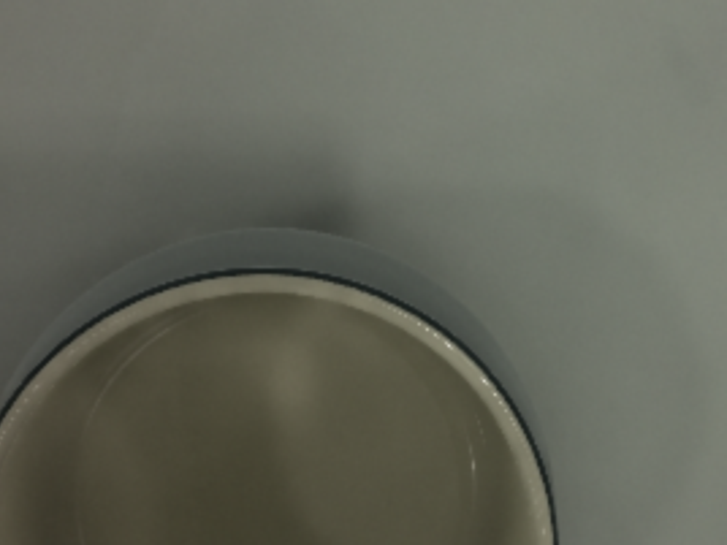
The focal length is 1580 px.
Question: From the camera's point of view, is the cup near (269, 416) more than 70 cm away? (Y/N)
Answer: N

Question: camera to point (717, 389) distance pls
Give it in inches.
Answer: It's 12.0 in away.

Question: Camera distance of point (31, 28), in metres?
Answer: Approximately 0.300 m.

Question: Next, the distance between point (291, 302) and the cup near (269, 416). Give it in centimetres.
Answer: Best guess: 2.1 cm.

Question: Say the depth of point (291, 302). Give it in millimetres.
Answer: I'd estimate 295 mm.

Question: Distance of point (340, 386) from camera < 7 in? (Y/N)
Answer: N

